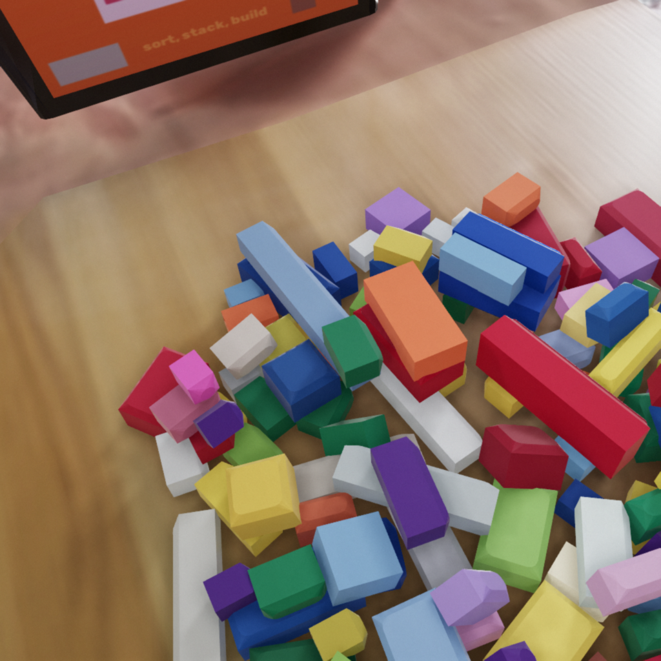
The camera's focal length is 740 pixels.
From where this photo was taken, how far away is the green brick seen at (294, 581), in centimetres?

17.2

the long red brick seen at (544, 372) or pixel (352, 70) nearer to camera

long red brick seen at (544, 372)

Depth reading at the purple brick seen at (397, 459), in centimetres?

18.0

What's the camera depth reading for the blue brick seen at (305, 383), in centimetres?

20.2

